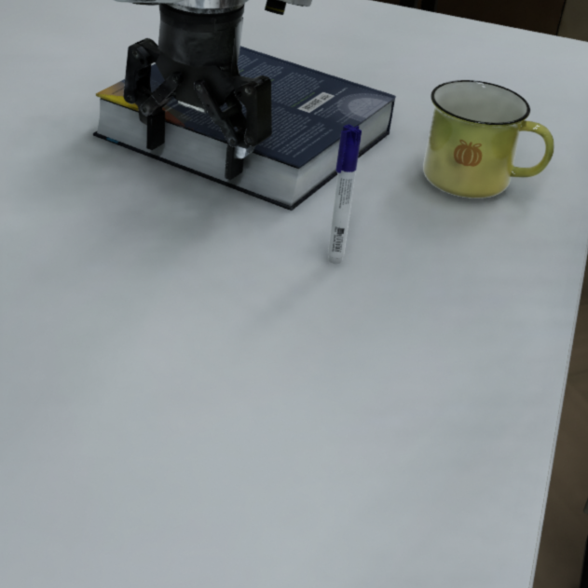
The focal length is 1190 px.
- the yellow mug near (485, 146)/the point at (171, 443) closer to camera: The point at (171, 443)
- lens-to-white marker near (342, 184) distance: 100.3 cm
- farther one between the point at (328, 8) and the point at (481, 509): The point at (328, 8)
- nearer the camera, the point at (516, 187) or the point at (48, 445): The point at (48, 445)
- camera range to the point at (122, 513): 77.9 cm
